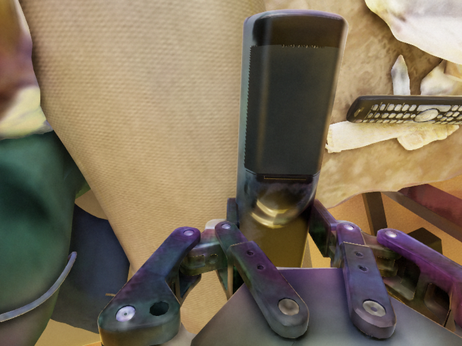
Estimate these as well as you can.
Quick one: in the hand's frame, is the black remote control at pixel 448,109 up or down from the tool line, and how far, in millimeters? Use signs: + is up.
60
Still short of the black remote control at pixel 448,109 after the jaws advance 410 mm straight ahead?
no
left or right to line up w/ the black remote control at pixel 448,109?
right
